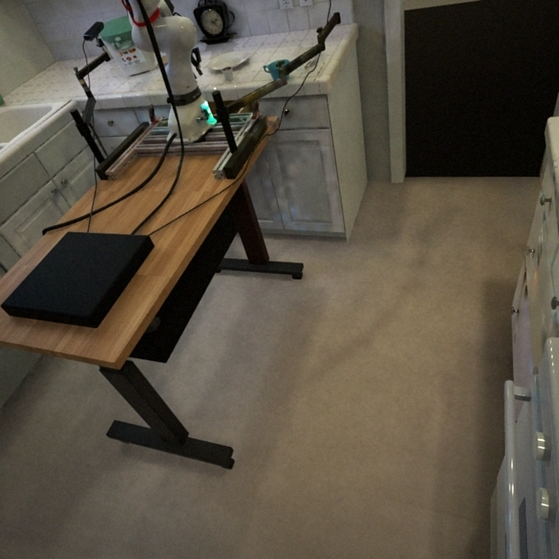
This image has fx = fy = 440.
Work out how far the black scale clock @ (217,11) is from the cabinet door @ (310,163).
The straight-line distance between the black scale clock @ (217,11) and the cabinet door @ (310,163) is 3.2 ft.
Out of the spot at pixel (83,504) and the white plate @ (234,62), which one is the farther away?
In this photo, of the spot at pixel (83,504) and the white plate @ (234,62), the more distant one is the white plate @ (234,62).
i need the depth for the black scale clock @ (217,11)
Seen from the camera, the black scale clock @ (217,11) lies at a depth of 7.6 ft.
